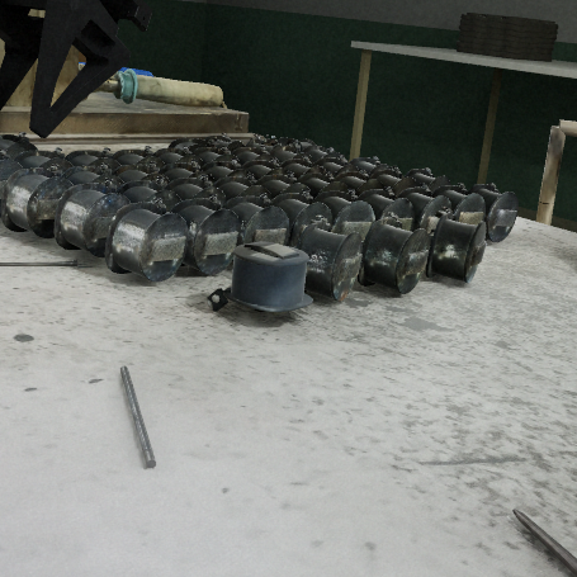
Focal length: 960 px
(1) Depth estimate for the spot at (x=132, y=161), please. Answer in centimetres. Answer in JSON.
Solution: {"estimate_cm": 56.9}
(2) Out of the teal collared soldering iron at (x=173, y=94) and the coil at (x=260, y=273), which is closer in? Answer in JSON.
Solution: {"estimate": "coil"}
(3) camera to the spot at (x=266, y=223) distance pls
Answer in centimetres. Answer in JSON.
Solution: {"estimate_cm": 46.3}
